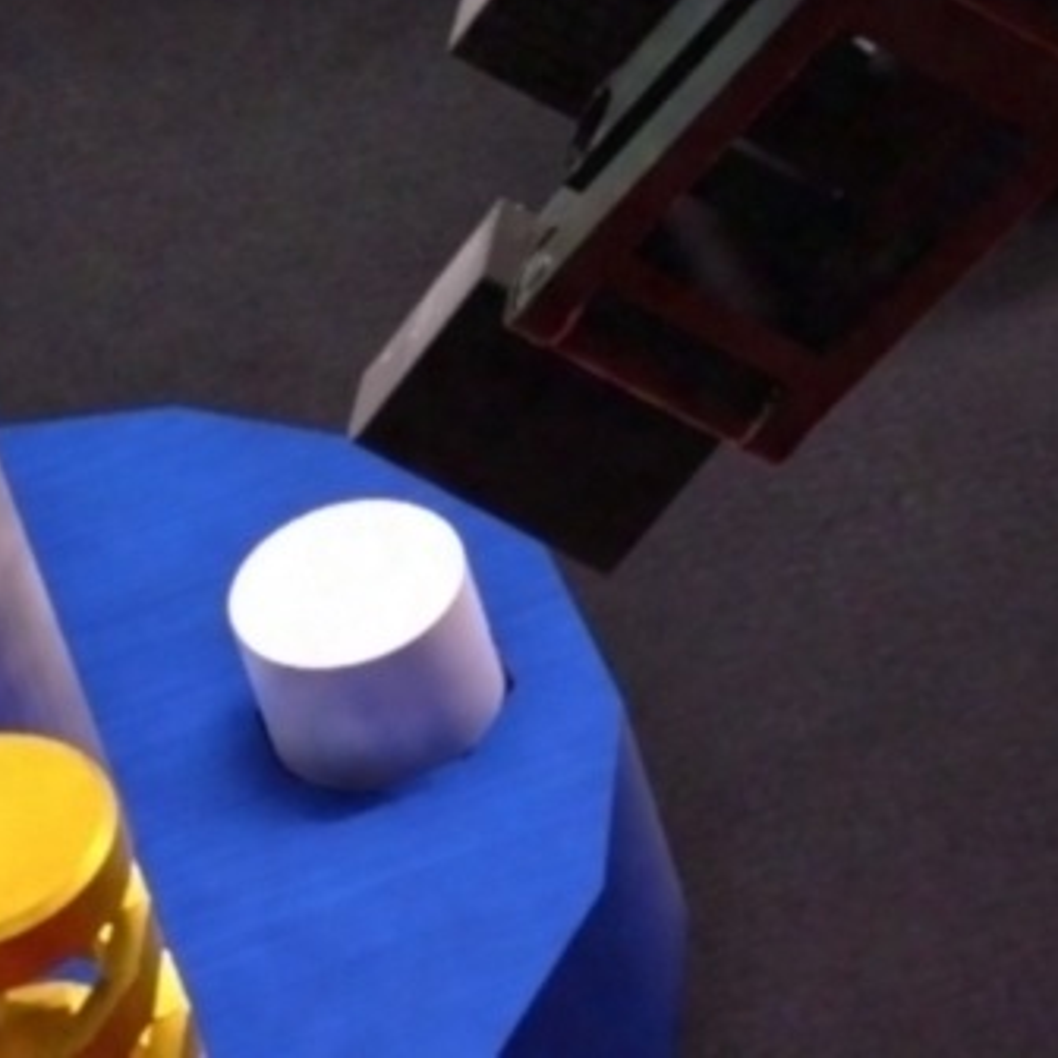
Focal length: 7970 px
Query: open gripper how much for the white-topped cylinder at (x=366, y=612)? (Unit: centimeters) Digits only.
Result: 1.8
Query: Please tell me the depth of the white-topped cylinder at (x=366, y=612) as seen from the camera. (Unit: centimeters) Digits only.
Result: 58.8
